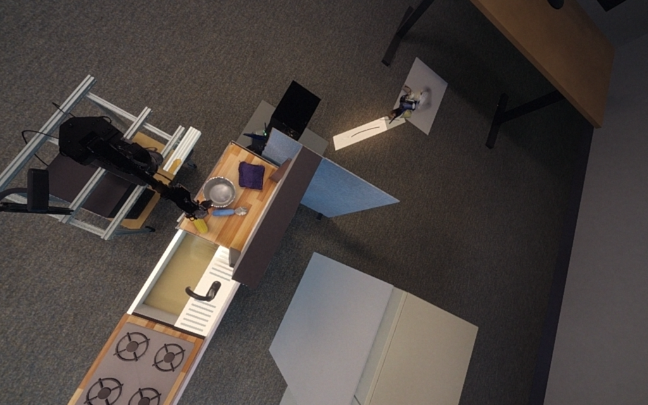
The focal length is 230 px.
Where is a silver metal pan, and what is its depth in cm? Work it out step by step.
Location: (211, 189)
Edge pixels: (208, 180), (230, 203)
Size in the image = √((230 − 208)² + (203 − 180)²) = 32 px
Physical size ≈ 11.7 cm
Depth = focal length × physical size / size in the image = 230 × 11.7 / 32 = 84.1 cm
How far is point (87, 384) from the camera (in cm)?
73.7
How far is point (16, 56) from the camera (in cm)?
114.9
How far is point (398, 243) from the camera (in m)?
1.801
